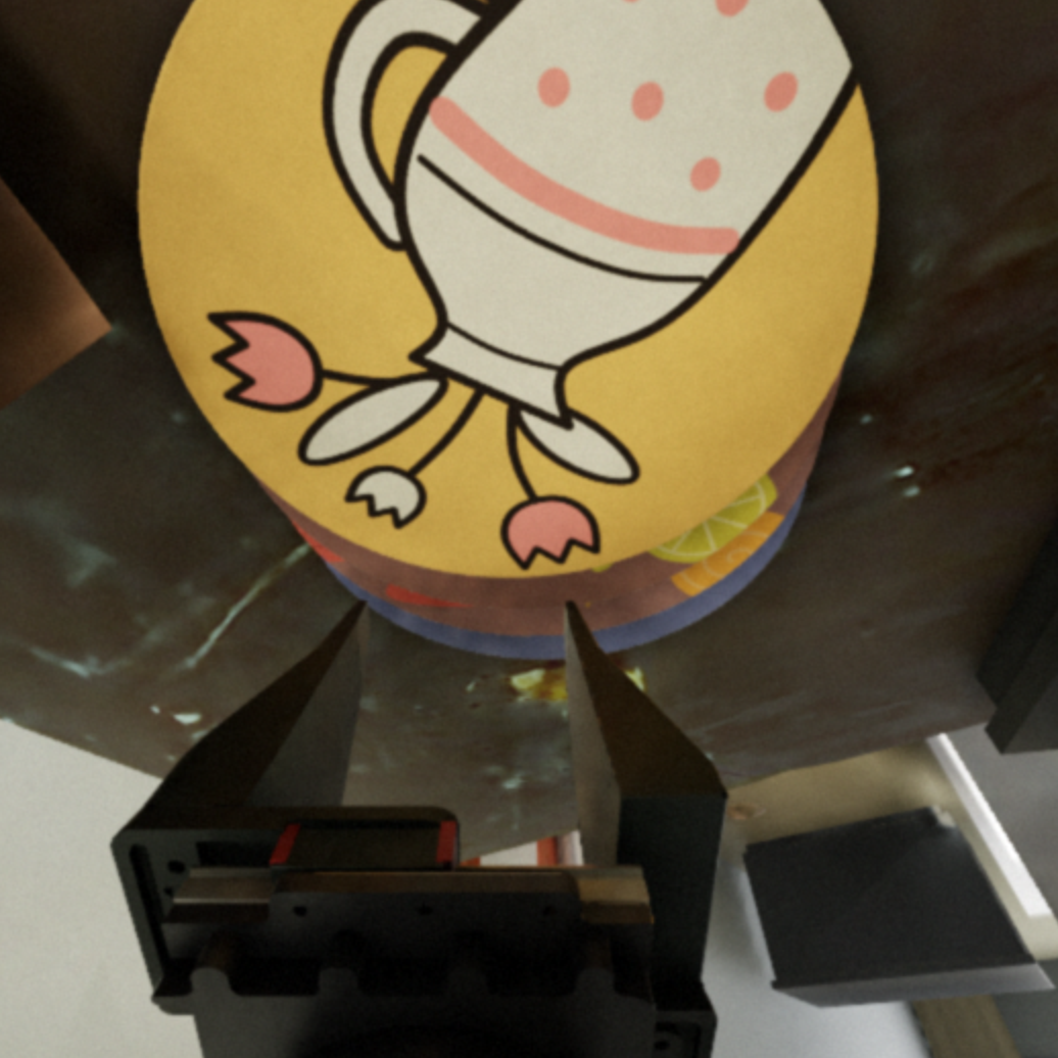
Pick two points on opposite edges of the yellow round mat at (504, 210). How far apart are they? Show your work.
Actual size ≈ 14.7 cm
Opposite edges: (139, 210), (878, 210)
Size in the image = 878 − 139 = 739 px
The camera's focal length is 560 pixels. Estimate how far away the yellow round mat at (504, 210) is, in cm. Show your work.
Depth = focal length × actual size ÷ size in the image = 560 × 14.7 ÷ 739 = 11.1 cm
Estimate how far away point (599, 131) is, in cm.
10.2
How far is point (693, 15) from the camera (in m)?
0.091
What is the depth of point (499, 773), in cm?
30.9
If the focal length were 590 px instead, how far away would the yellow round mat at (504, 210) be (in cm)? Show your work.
Depth = focal length × actual size ÷ size in the image = 590 × 14.7 ÷ 739 = 11.7 cm
